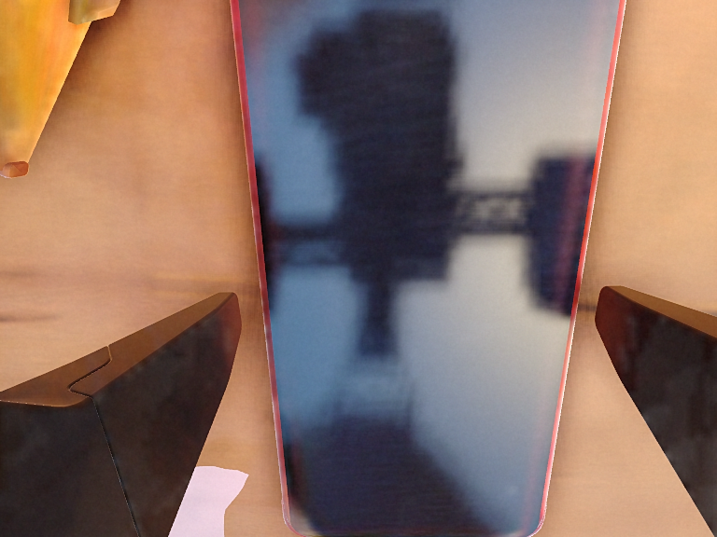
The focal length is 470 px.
| point (682, 149) distance (gripper tips) (m) | 0.07 |
| move to point (649, 241) in tool frame (m) | right: 0.06, up: 0.01 and forward: 0.01 |
| point (679, 109) range from camera (m) | 0.11 |
| wrist-cam fingertip alignment to point (679, 109) (m) | right: 0.06 and up: 0.04 |
